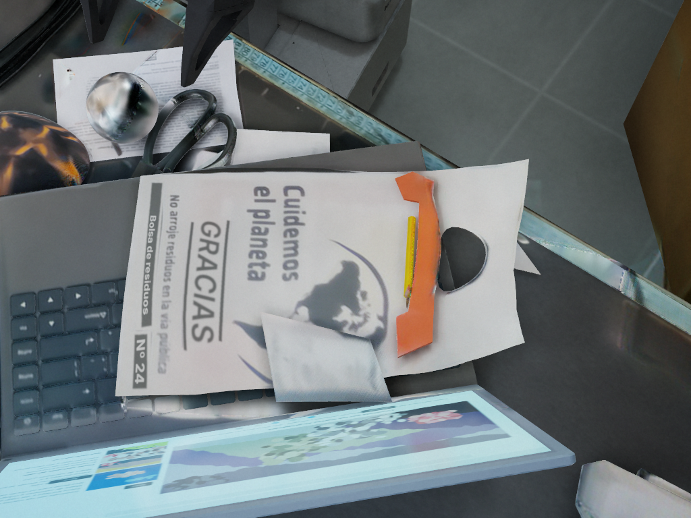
Input: How far is the black cable ties at (x=50, y=23) from the scissors at (x=203, y=125)? Measure in centimetres.
Output: Somewhere around 17.4 cm.
Input: I'd like the real length of the small whitish paper at (x=347, y=376), please. Measure in centimetres.
Output: Around 7.5 cm, longest side.
Input: Grasp planning: width of the small whitish paper at (x=347, y=376)? Measure in centimetres.
Output: 5.3 cm or so.
Input: would the chrome metal ball at (x=119, y=94) be more than 8 cm across
Answer yes or no.
Output: No
Input: What's the depth of the black cable ties at (x=50, y=23) in this frame? Measure in centimetres.
Output: Roughly 85.5 cm from the viewpoint.
